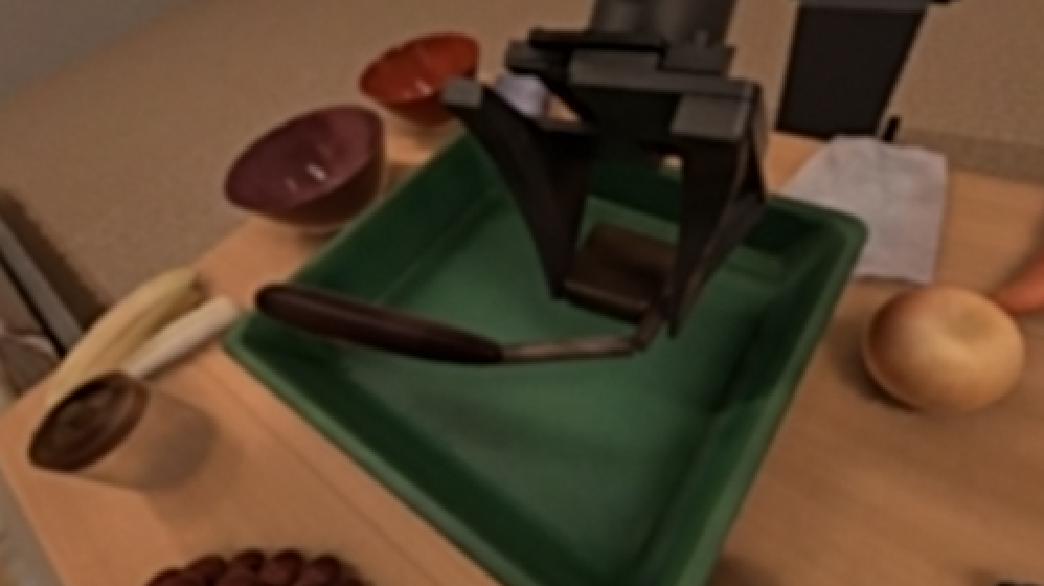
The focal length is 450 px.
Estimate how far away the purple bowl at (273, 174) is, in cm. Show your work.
Physical size ≈ 15.4 cm
Edges: (228, 168), (386, 168)
Apparent size = 386 - 228 = 158 px
Depth = focal length · physical size / apparent size = 450 · 15.4 / 158 = 43.9 cm
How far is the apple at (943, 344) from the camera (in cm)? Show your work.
Physical size ≈ 6.6 cm
Edges: (943, 286), (943, 410)
Apparent size = 410 - 286 = 124 px
Depth = focal length · physical size / apparent size = 450 · 6.6 / 124 = 24.0 cm
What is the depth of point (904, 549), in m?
0.231
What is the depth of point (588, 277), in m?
0.238
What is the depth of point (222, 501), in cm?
31.0
